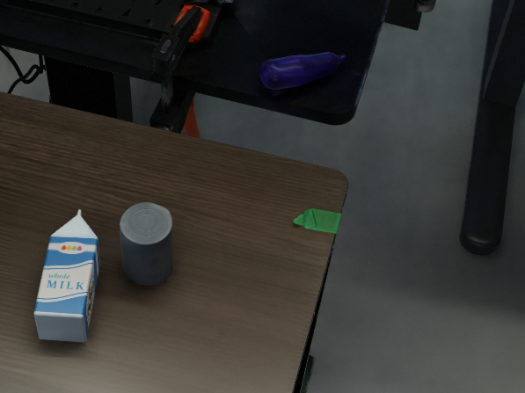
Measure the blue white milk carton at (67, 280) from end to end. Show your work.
Actual size ≈ 11.2 cm
Edge pixels: (57, 340), (80, 210)
Apparent size = √((80 − 57)² + (340 − 210)²) = 132 px
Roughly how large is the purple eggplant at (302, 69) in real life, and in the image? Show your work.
Actual size ≈ 7.8 cm
Edge pixels: (259, 76), (338, 64)
Apparent size = √((338 − 259)² + (76 − 64)²) = 80 px
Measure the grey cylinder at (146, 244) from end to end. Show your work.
Actual size ≈ 7.3 cm
Edge pixels: (146, 202), (146, 285)
Apparent size = 285 − 202 = 83 px
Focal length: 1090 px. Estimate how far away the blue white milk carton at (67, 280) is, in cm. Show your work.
Distance = focal length × actual size ÷ apparent size = 1090 × 11.2 ÷ 132 = 92.5 cm
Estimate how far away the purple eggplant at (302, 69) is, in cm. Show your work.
Distance = focal length × actual size ÷ apparent size = 1090 × 7.8 ÷ 80 = 106.3 cm
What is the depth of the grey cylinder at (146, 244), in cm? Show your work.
Distance = focal length × actual size ÷ apparent size = 1090 × 7.3 ÷ 83 = 95.9 cm
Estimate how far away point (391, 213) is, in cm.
186.0
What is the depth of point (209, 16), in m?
1.06
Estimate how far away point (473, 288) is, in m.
1.77
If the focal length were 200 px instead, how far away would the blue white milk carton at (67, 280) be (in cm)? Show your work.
Distance = focal length × actual size ÷ apparent size = 200 × 11.2 ÷ 132 = 17.0 cm
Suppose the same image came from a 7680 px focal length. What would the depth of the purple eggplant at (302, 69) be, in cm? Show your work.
Distance = focal length × actual size ÷ apparent size = 7680 × 7.8 ÷ 80 = 748.8 cm
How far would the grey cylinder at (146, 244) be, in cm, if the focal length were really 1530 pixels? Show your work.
Distance = focal length × actual size ÷ apparent size = 1530 × 7.3 ÷ 83 = 134.6 cm
